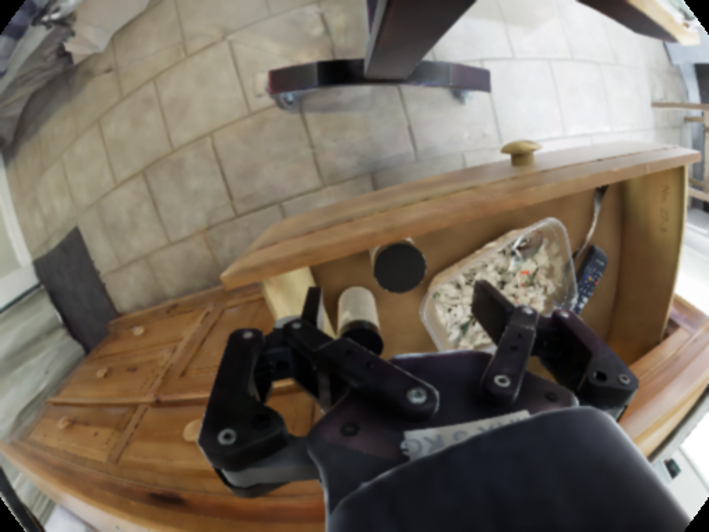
depth reading for the spot at pixel (625, 290) = 33.6 centimetres
the spot at pixel (371, 356) distance from viewpoint = 8.6 centimetres
distance camera to the spot at pixel (223, 198) = 89.0 centimetres
